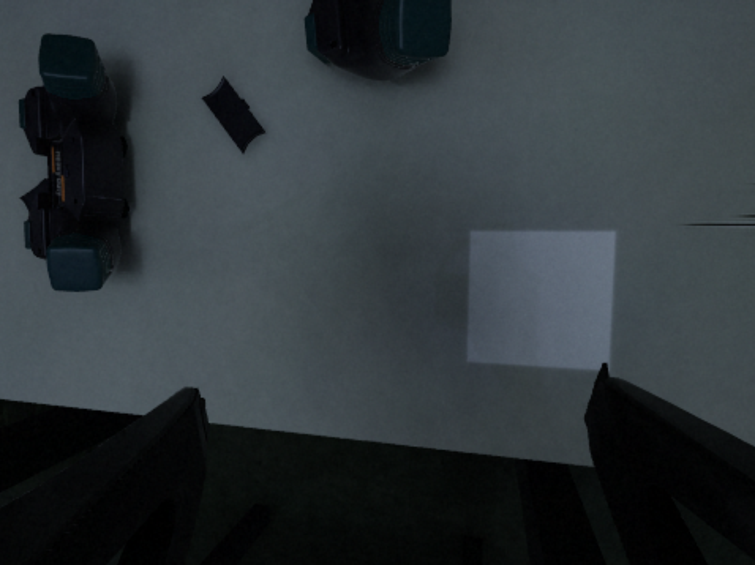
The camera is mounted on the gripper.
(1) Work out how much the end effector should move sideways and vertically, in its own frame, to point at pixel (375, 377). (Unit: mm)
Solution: 1 mm right, then 148 mm down
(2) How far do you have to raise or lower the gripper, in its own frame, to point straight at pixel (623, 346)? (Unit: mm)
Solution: 106 mm down
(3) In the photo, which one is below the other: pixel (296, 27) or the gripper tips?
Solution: the gripper tips
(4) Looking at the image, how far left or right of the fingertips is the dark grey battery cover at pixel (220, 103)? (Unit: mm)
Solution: 106 mm left
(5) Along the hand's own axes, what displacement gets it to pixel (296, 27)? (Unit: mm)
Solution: 51 mm left, then 56 mm up, then 293 mm forward
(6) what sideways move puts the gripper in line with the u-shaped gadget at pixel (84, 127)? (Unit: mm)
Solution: 192 mm left
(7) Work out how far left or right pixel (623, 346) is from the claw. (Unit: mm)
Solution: 146 mm right
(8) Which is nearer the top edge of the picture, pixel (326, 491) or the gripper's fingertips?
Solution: the gripper's fingertips
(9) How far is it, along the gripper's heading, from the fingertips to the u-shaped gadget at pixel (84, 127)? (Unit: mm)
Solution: 261 mm
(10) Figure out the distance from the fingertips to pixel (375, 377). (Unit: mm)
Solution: 234 mm
